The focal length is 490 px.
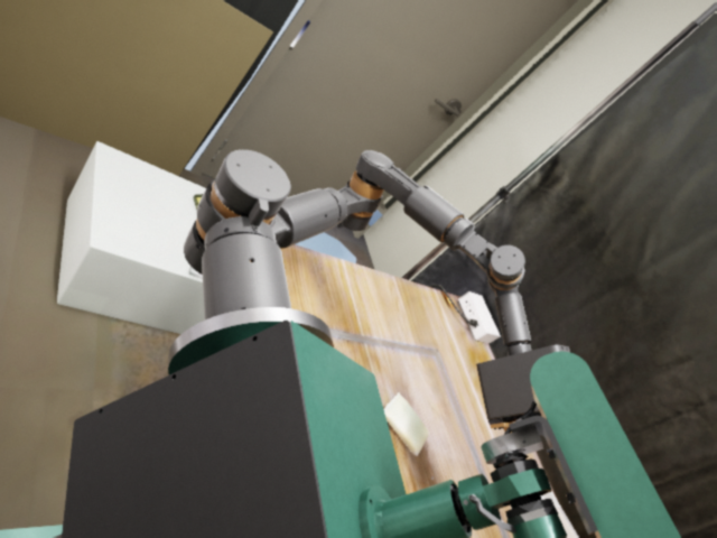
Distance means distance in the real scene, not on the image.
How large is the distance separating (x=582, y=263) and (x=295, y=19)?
1398 mm

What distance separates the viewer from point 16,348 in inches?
55.39

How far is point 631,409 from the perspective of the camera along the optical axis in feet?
3.566

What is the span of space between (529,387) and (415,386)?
14.76 inches

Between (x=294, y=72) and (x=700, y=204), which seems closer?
(x=700, y=204)

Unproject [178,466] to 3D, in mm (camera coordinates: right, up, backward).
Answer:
(-140, -154, -379)

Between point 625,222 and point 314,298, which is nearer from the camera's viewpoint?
point 314,298

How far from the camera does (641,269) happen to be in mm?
1114

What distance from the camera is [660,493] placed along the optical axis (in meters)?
1.010

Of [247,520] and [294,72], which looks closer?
[247,520]

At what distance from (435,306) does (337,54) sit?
1276 millimetres

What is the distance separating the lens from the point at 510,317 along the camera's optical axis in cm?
77.1

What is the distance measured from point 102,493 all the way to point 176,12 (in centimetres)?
172.2

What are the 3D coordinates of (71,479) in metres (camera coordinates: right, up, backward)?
(-0.250, -0.183, -0.424)

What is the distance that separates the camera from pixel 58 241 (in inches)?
66.40

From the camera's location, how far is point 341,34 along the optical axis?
1985 mm

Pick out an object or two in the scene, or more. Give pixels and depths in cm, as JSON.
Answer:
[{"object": "white box", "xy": [487, 333], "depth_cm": 133.5}]

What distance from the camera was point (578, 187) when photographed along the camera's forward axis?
1.271 meters
